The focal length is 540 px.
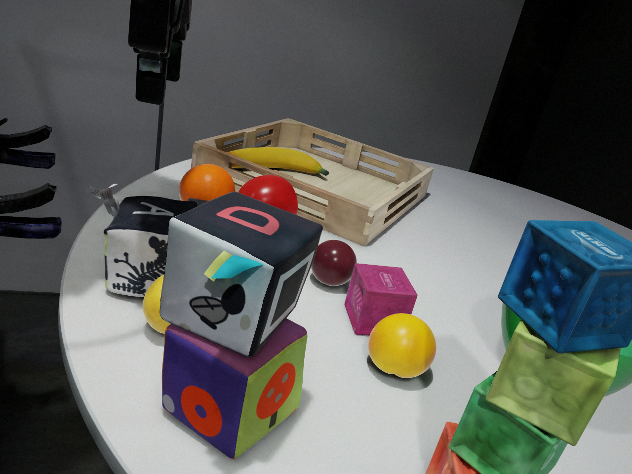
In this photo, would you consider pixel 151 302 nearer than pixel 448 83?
Yes

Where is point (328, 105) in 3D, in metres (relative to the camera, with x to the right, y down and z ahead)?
(0.035, -0.382, 1.570)

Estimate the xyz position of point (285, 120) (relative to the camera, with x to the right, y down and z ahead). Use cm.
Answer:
(-5.7, -21.9, 102.2)

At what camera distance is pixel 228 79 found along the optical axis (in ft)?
4.862

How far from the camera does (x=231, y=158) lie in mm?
787

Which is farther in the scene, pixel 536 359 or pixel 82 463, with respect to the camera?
pixel 82 463

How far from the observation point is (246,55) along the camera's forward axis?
1460 mm

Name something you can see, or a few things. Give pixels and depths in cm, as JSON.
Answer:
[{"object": "blue block", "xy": [582, 305], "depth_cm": 27.5}, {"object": "soft block", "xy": [238, 388], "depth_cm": 35.2}, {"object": "yellow fruit", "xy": [388, 343], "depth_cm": 47.7}]

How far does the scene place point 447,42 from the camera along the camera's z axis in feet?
5.089

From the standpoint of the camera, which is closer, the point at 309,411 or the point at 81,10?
the point at 309,411

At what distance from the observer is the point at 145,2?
15.21 inches

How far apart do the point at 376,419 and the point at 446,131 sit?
4.500 ft

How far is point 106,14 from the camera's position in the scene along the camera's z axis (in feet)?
4.428

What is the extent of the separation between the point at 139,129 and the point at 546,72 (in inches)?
48.21

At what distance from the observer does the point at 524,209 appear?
1.011 meters

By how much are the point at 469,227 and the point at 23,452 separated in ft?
3.471

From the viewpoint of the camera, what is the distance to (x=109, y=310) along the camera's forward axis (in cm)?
50.3

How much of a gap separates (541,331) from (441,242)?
19.73 inches
